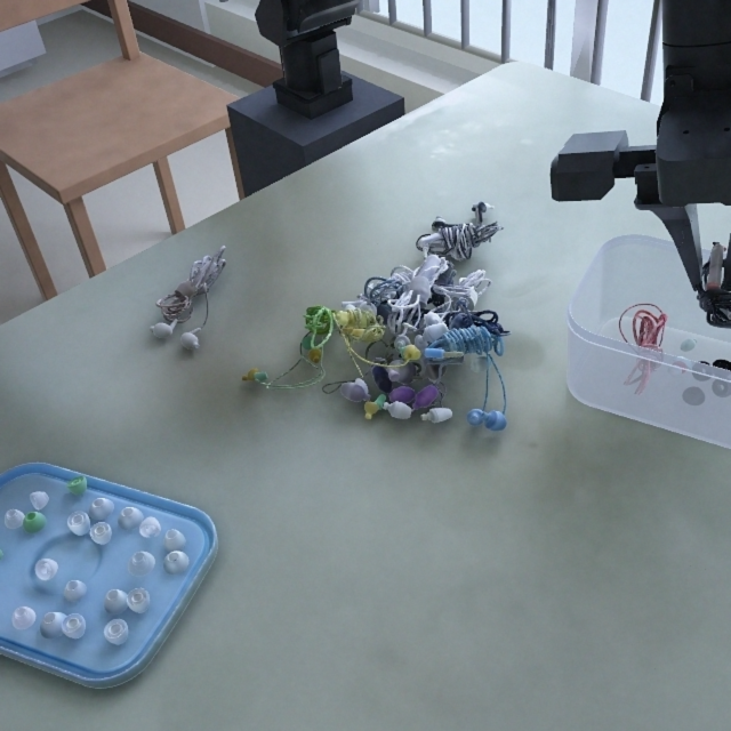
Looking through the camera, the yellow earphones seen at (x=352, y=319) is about 0.613 meters away.
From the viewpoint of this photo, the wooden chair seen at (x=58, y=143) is 1.613 meters away.
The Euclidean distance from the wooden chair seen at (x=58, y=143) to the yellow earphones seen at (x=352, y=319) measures 1.209 meters.
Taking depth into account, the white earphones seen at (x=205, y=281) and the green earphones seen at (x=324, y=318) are 0.121 meters apart.
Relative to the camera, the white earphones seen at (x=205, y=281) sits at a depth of 0.699 meters.
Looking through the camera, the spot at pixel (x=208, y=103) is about 1.688 meters away.
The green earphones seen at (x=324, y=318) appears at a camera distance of 0.640 meters.
